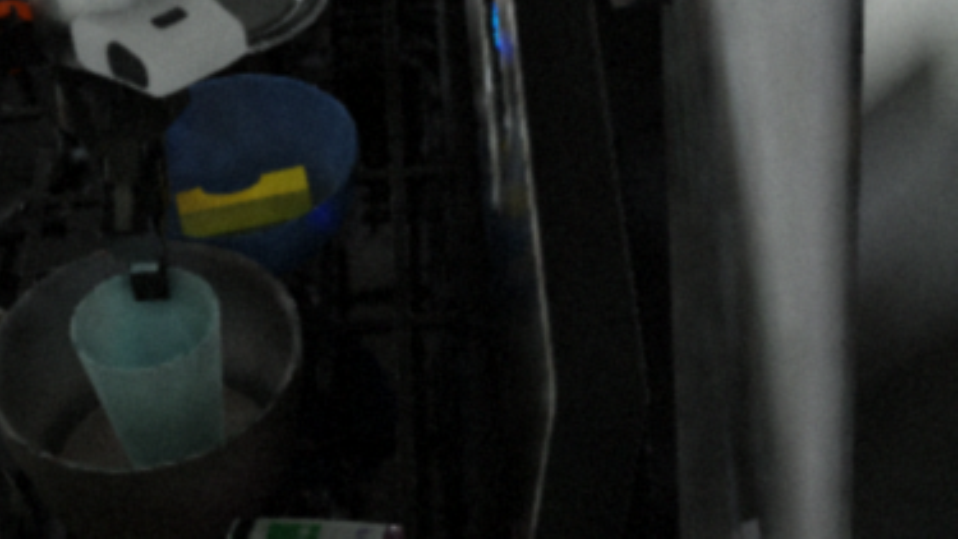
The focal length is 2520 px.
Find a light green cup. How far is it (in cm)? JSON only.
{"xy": [134, 346], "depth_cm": 154.4}
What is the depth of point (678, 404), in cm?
234.0
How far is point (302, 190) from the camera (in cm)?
171.3
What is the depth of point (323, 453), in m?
1.644
